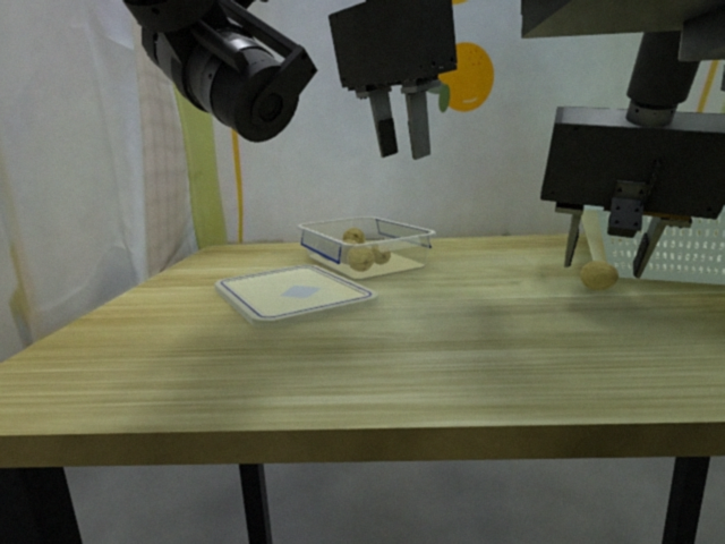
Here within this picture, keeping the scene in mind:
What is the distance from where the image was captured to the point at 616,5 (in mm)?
167

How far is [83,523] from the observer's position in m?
1.193

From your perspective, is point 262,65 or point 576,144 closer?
point 262,65

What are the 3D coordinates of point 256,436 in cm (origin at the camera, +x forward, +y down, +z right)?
(29.8, 10.7, -6.9)

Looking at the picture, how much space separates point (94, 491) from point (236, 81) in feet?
4.593

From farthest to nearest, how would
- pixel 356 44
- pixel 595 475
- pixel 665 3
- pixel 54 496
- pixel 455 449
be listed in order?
pixel 595 475, pixel 356 44, pixel 54 496, pixel 455 449, pixel 665 3

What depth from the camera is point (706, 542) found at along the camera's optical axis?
1060mm

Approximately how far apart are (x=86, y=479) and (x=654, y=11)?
1.657 m

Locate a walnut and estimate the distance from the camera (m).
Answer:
(605, 274), 0.516 m

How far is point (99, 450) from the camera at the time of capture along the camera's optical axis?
304mm

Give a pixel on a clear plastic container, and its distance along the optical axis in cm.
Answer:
[392,253], 62.3 cm

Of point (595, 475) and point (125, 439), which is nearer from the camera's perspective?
point (125, 439)

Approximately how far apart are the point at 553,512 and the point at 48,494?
116.3 cm

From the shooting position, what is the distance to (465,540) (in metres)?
1.093

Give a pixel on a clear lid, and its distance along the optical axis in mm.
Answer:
(337, 295), 535 mm

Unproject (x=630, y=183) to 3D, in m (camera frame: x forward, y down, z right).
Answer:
(0.432, -0.084, 0.252)

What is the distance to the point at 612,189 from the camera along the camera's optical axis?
0.444 meters

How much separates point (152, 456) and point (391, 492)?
1085mm

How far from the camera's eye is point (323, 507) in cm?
121.2

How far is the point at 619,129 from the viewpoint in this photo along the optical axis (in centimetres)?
40.8
